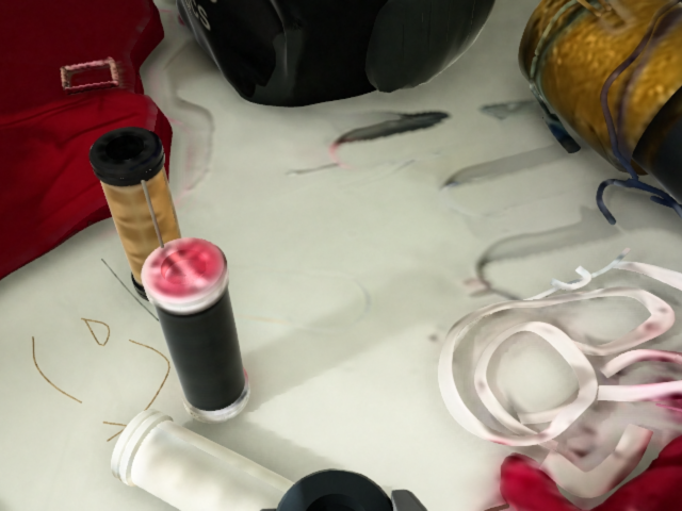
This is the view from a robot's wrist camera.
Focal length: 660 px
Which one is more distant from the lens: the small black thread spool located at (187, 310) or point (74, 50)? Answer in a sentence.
Point (74, 50) is deeper.
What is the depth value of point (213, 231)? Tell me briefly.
Roughly 9.3 in.
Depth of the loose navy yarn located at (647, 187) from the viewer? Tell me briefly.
About 9.7 in.
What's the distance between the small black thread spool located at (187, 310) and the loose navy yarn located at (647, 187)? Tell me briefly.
Best guess: 7.1 in.
